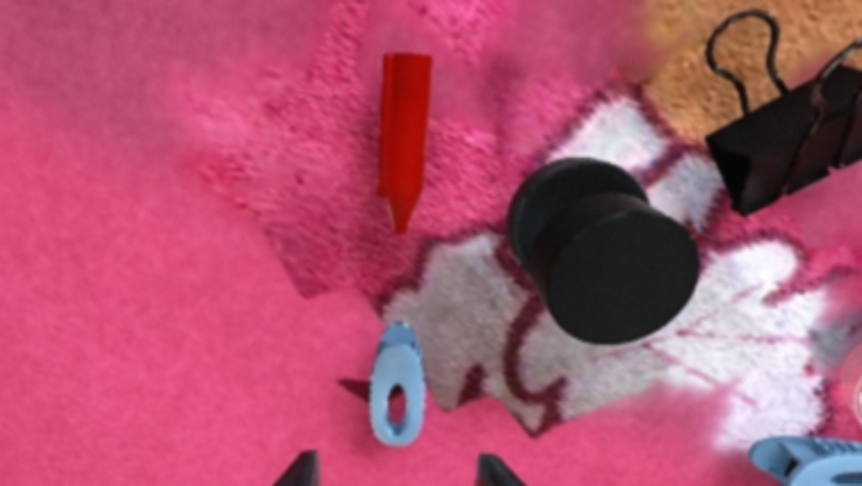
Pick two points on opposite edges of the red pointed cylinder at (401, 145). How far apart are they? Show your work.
Actual size ≈ 4.0 cm
Endpoints: (395, 232), (408, 52)
Apparent size = sqrt((408 - 395)^2 + (232 - 52)^2) = 180 px
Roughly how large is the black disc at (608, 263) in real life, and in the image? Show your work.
Actual size ≈ 3.3 cm
Endpoints: (557, 212), (667, 322)
Apparent size = sqrt((667 - 557)^2 + (322 - 212)^2) = 156 px
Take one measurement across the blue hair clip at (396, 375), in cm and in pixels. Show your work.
Actual size ≈ 3.5 cm
Endpoints: (396, 321), (396, 444)
Apparent size = 444 - 321 = 123 px
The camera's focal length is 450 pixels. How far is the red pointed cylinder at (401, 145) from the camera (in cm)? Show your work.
Depth = focal length * actual size / apparent size = 450 * 4.0 / 180 = 10.0 cm
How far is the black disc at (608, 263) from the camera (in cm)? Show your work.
Depth = focal length * actual size / apparent size = 450 * 3.3 / 156 = 9.5 cm
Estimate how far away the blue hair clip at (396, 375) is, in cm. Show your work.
Depth = focal length * actual size / apparent size = 450 * 3.5 / 123 = 12.8 cm
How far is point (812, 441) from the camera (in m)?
0.121
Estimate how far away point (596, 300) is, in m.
0.095
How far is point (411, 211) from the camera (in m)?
0.107
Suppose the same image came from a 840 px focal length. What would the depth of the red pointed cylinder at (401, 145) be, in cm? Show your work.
Depth = focal length * actual size / apparent size = 840 * 4.0 / 180 = 18.7 cm
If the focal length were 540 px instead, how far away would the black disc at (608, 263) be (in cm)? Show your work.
Depth = focal length * actual size / apparent size = 540 * 3.3 / 156 = 11.4 cm
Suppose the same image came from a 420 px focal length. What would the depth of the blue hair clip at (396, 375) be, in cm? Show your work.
Depth = focal length * actual size / apparent size = 420 * 3.5 / 123 = 12.0 cm
